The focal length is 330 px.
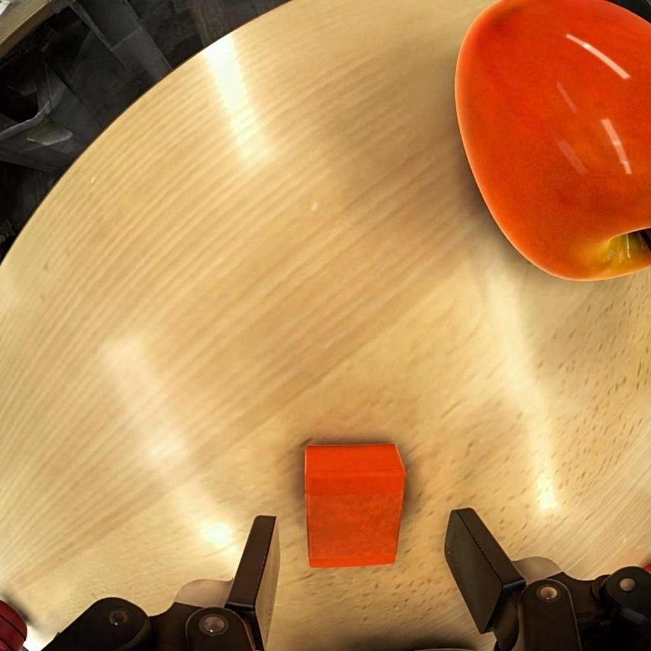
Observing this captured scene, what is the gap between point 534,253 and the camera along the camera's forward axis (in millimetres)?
68

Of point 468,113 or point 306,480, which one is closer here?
point 468,113

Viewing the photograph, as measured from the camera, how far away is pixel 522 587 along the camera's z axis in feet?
0.166

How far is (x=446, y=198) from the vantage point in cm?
9.5

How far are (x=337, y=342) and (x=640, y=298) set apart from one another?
0.446ft

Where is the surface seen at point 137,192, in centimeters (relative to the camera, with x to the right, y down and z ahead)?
(-6.4, -4.5, 9.3)

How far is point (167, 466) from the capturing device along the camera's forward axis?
10.1 cm

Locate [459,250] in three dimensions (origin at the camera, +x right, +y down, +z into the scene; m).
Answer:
(0.042, -0.024, 0.097)

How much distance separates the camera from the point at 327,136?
0.093 metres

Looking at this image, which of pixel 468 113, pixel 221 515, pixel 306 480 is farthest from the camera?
pixel 221 515

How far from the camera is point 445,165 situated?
94 mm

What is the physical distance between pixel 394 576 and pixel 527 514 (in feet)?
0.202

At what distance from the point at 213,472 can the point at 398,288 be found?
8.6cm

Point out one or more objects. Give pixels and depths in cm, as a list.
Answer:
- red block (356, 485): 8.2 cm

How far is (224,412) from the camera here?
0.327ft

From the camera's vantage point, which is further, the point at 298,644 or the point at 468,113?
the point at 298,644

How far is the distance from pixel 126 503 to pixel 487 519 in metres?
0.144

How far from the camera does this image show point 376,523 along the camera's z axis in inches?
3.27
